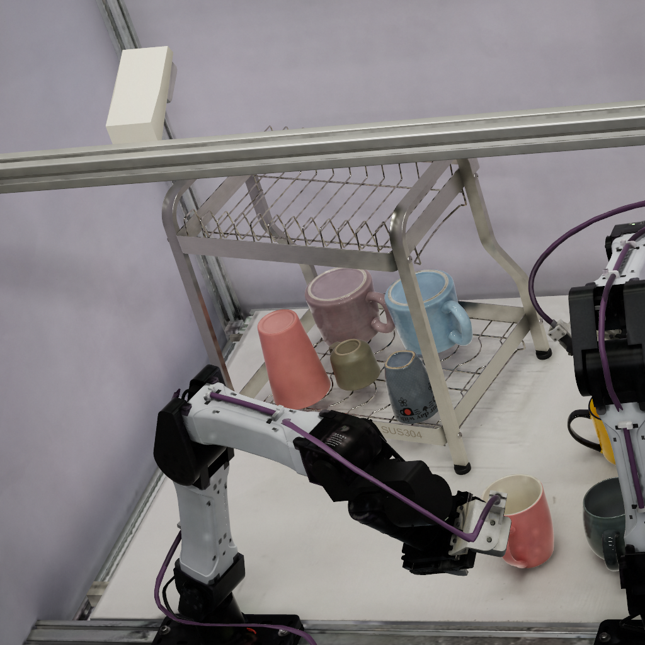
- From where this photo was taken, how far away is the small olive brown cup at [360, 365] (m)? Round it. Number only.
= 3.3
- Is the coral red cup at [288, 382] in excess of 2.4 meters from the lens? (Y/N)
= Y
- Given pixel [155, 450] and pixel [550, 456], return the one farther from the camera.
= pixel [550, 456]
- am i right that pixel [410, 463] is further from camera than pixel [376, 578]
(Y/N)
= N
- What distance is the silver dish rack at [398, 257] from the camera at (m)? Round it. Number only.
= 3.0
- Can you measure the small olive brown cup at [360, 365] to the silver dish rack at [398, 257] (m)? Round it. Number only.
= 0.3
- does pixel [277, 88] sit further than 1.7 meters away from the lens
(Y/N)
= Y
